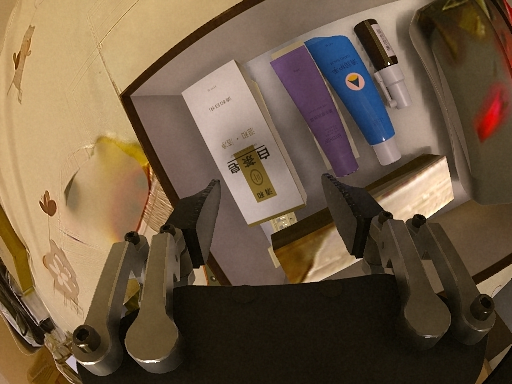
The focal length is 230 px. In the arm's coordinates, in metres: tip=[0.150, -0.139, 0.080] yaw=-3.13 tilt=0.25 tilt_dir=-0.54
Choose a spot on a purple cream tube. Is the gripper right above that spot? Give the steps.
Purple cream tube: at (319, 102)
Where the gripper would land: (280, 166)
Error right in the image: about 0.034 m
Error up in the image: about 0.052 m
Image right, in the arm's axes = (cos(yaw), sin(yaw)) = (cos(-3.13), sin(-3.13)) = (-1.000, -0.012)
Image up, in the arm's axes = (-sin(yaw), cos(yaw)) = (0.012, -1.000)
Move = error right * image right + error up * image up = 0.034 * (-1.000, -0.012) + 0.052 * (0.012, -1.000) = (-0.033, -0.052) m
Target = tip + move = (0.150, -0.139) + (-0.033, -0.052) = (0.117, -0.191) m
Length of the move = sqrt((-0.033)^2 + (-0.052)^2) = 0.062 m
Lined up (within 0.02 m)? 0.062 >= 0.02, so no
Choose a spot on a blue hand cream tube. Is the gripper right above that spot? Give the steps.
Blue hand cream tube: at (365, 98)
Where the gripper would land: (280, 166)
Error right in the image: about 0.077 m
Error up in the image: about 0.056 m
Image right, in the arm's axes = (cos(yaw), sin(yaw)) = (cos(-3.13), sin(-3.13)) = (-1.000, -0.012)
Image up, in the arm's axes = (-sin(yaw), cos(yaw)) = (0.012, -1.000)
Move = error right * image right + error up * image up = 0.077 * (-1.000, -0.012) + 0.056 * (0.012, -1.000) = (-0.076, -0.057) m
Target = tip + move = (0.150, -0.139) + (-0.076, -0.057) = (0.074, -0.196) m
Length of the move = sqrt((-0.076)^2 + (-0.057)^2) = 0.095 m
Lined up (within 0.02 m)? 0.095 >= 0.02, so no
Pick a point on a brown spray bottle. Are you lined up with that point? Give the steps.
Brown spray bottle: at (377, 50)
Where the gripper would land: (280, 166)
Error right in the image: about 0.091 m
Error up in the image: about 0.103 m
Image right, in the arm's axes = (cos(yaw), sin(yaw)) = (cos(-3.13), sin(-3.13)) = (-1.000, -0.012)
Image up, in the arm's axes = (-sin(yaw), cos(yaw)) = (0.012, -1.000)
Move = error right * image right + error up * image up = 0.091 * (-1.000, -0.012) + 0.103 * (0.012, -1.000) = (-0.090, -0.104) m
Target = tip + move = (0.150, -0.139) + (-0.090, -0.104) = (0.060, -0.243) m
Length of the move = sqrt((-0.090)^2 + (-0.104)^2) = 0.138 m
Lined up (within 0.02 m)? 0.138 >= 0.02, so no
